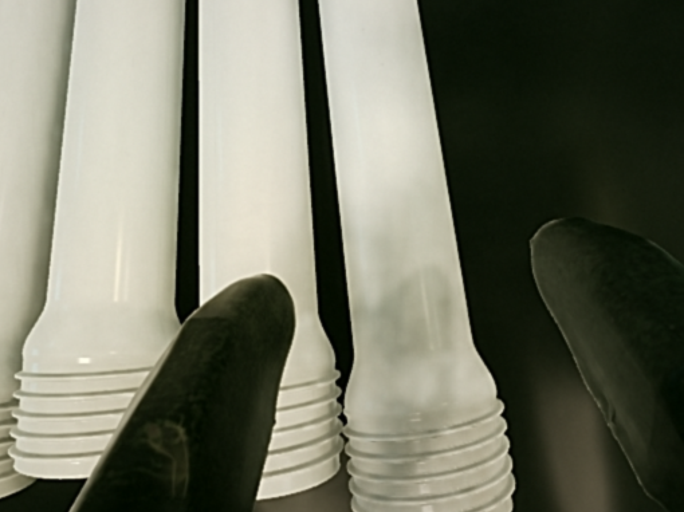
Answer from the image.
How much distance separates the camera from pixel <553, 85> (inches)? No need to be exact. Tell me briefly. Roughly 7 inches.
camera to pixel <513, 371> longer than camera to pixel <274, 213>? Yep.
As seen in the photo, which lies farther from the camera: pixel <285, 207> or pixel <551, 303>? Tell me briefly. pixel <285, 207>
